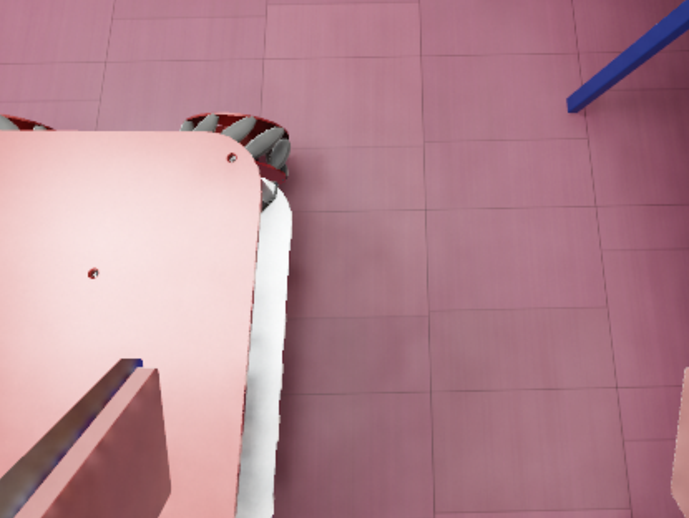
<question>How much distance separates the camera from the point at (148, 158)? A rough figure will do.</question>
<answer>72 centimeters from the camera.</answer>
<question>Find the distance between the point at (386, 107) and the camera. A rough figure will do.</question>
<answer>Depth: 104 centimeters.</answer>
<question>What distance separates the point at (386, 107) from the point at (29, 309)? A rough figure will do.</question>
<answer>Estimated: 64 centimeters.</answer>
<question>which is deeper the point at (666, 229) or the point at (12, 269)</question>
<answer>The point at (666, 229) is further away.</answer>
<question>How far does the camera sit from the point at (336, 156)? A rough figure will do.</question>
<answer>About 104 centimeters.</answer>
